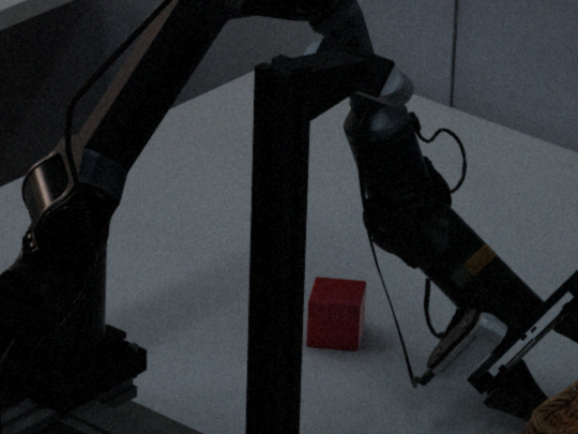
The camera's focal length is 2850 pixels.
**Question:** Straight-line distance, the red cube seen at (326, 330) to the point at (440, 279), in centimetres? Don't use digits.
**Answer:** twenty centimetres

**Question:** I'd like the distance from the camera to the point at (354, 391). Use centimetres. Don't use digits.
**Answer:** two hundred fifty-six centimetres

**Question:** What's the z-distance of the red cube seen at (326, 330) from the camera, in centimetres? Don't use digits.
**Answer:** two hundred sixty-two centimetres

